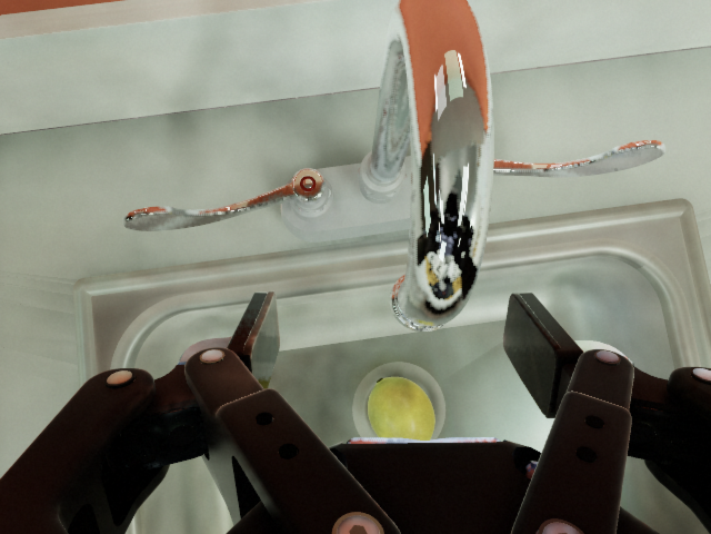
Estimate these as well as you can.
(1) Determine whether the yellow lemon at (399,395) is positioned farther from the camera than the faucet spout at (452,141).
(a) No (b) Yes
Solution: b
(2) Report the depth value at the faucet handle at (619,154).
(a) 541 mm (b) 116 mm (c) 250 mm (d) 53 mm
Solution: c
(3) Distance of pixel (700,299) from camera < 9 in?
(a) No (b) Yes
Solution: a
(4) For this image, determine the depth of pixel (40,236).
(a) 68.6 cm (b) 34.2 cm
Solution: b
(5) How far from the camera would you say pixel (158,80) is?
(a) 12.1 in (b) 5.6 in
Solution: a
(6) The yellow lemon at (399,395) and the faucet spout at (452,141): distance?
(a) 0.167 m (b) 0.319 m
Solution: b
